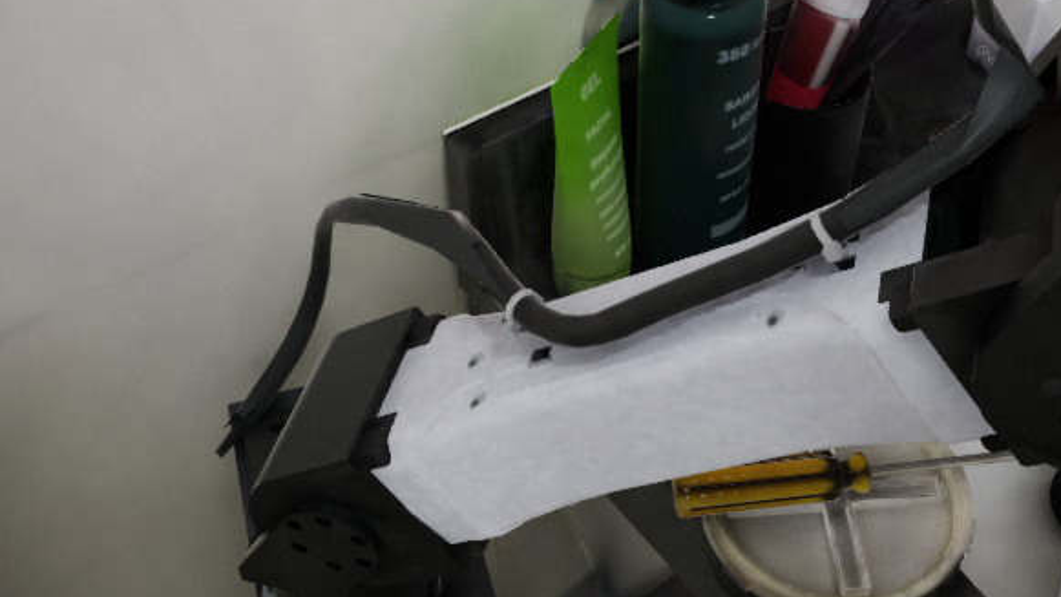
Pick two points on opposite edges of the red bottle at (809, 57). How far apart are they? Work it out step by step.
Physical size: about 3.1 cm
Edges: (779, 46), (837, 67)
Size in pixels = sqrt((837 - 779)^2 + (67 - 46)^2) = 62 px
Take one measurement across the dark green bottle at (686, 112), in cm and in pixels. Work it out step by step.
Physical size: about 5.5 cm
Edges: (637, 111), (755, 114)
Size in pixels = sqrt((755 - 637)^2 + (114 - 111)^2) = 118 px
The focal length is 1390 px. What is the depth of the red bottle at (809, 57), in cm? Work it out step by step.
Distance = focal length * physical size / size in pixels = 1390 * 3.1 / 62 = 69.5 cm
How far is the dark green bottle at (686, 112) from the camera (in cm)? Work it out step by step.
Distance = focal length * physical size / size in pixels = 1390 * 5.5 / 118 = 64.8 cm
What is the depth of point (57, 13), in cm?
50.0
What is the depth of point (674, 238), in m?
0.688
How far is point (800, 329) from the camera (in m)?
0.353
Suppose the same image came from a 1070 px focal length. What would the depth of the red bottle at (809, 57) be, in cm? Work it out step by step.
Distance = focal length * physical size / size in pixels = 1070 * 3.1 / 62 = 53.5 cm
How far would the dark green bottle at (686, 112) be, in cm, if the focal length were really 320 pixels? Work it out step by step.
Distance = focal length * physical size / size in pixels = 320 * 5.5 / 118 = 14.9 cm
